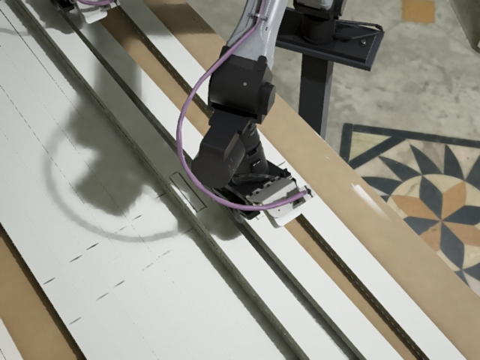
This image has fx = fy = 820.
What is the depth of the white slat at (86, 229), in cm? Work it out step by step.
True size ≈ 4.2 cm
Opposite edges: (75, 238), (97, 222)
Size in pixels = √((97 − 75)² + (238 − 222)²) = 27 px
Depth = focal length × true size / size in pixels = 820 × 4.2 / 27 = 127.6 cm
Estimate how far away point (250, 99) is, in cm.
108.6
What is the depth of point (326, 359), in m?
1.132
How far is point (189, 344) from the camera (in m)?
1.188
